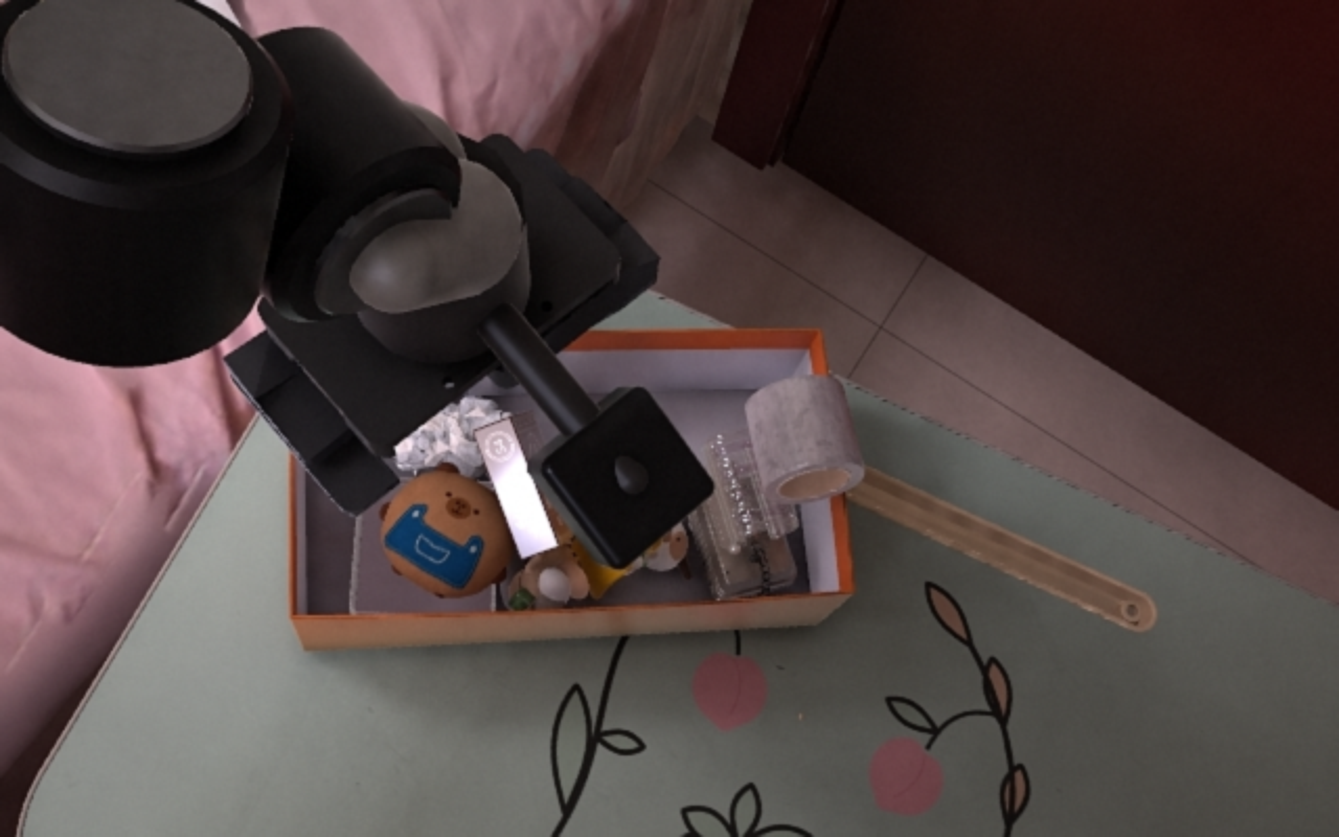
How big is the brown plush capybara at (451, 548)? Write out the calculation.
True size: about 5.9 cm
Edge pixels: (419, 475), (472, 596)
Size in the image = sqrt((472 - 419)^2 + (596 - 475)^2) = 132 px
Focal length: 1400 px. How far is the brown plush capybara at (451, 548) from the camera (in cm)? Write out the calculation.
Distance from the camera = focal length * true size / size in the image = 1400 * 5.9 / 132 = 62.6 cm
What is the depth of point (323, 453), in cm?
45.3
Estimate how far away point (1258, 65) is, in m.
1.01
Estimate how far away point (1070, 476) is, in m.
1.35
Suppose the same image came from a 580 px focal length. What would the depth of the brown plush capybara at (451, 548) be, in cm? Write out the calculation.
Distance from the camera = focal length * true size / size in the image = 580 * 5.9 / 132 = 25.9 cm
